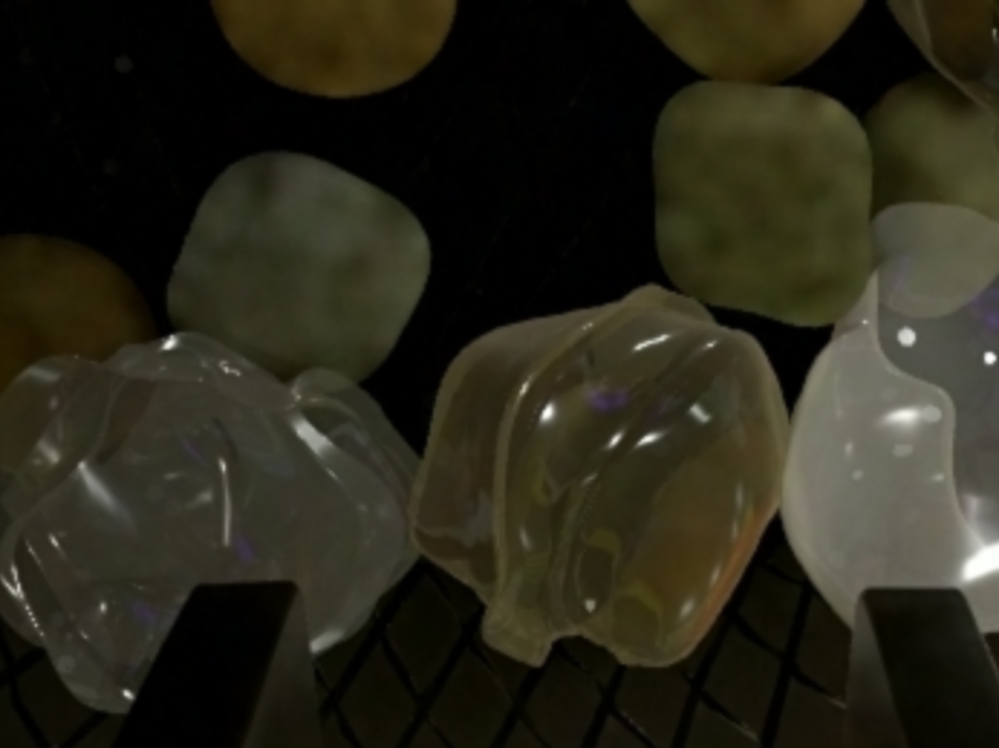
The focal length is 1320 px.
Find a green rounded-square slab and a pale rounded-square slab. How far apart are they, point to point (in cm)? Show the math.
Green rounded-square slab: pixel (731, 148), depth ≈ 13.1 cm
Pale rounded-square slab: pixel (264, 281), depth ≈ 13.2 cm
Gap in the image plane ≈ 4.8 cm
Depth gap = 13.2 − 13.1 = 0.1 cm
Distance = √(gap in the image plane² + depth gap²) = √(4.8² + 0.1²) = 4.8 cm
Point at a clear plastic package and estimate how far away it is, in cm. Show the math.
Location: (619, 518)
Opposite edges: (419, 475), (782, 475)
Span in the image = 782 − 419 = 363 px
Physical span ≈ 3.5 cm
Depth = focal length × physical span ÷ span in the image = 1320 × 3.5 ÷ 363 = 12.7 cm
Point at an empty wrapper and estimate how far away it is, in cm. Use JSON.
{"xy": [988, 382], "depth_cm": 12.4}
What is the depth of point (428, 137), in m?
0.135
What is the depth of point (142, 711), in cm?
7.6
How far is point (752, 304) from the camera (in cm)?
13.8
